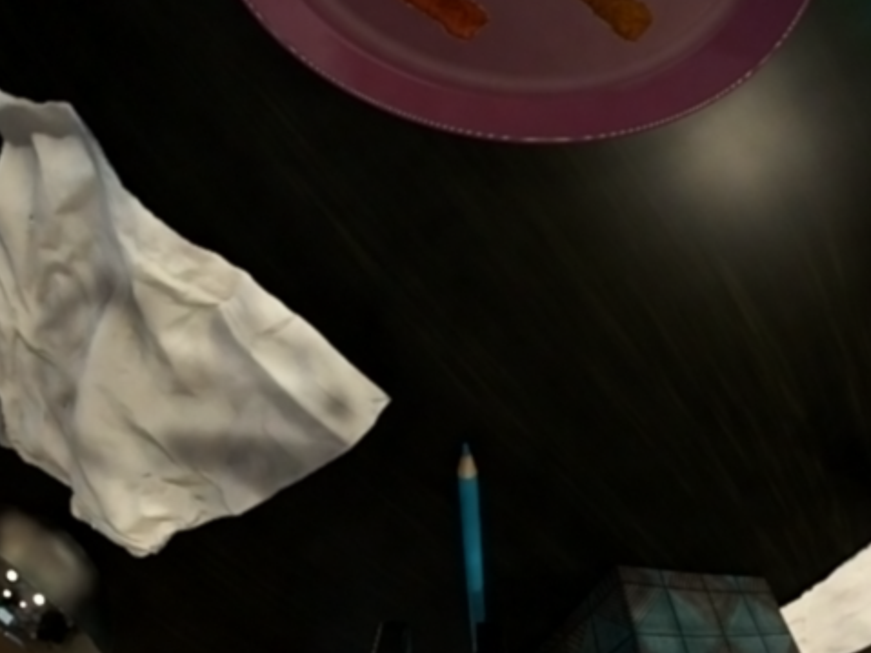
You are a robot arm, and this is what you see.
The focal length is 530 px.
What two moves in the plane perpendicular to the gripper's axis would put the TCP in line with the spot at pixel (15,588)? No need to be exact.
28cm to the left; 10cm down
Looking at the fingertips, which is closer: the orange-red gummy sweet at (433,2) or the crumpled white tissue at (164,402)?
the crumpled white tissue
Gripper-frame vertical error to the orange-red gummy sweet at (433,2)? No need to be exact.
17cm up
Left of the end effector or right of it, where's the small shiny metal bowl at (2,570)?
left
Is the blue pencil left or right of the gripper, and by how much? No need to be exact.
1cm to the right
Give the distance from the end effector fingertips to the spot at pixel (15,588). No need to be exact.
31cm
